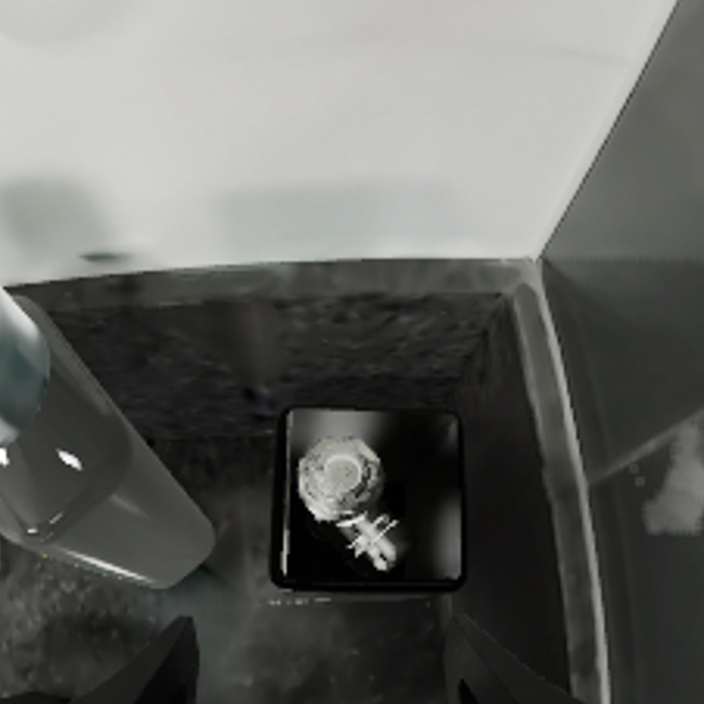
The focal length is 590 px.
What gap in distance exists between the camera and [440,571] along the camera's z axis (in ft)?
0.710

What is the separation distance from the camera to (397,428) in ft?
0.738

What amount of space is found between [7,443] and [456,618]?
11.3cm

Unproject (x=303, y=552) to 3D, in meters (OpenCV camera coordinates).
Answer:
(-0.025, 0.105, 0.293)

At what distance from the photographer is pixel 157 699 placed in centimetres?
8.3

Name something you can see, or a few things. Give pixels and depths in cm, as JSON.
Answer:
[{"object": "mouthwash bottle", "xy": [129, 496], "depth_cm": 15.6}]

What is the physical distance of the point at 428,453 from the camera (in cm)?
25.2

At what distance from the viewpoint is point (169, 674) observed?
0.297ft

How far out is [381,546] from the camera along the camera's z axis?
0.592 ft

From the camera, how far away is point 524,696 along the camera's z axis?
77 mm

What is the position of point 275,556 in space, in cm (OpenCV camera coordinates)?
(-2.5, 6.8, 18.5)

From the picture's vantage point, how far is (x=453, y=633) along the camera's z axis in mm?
113
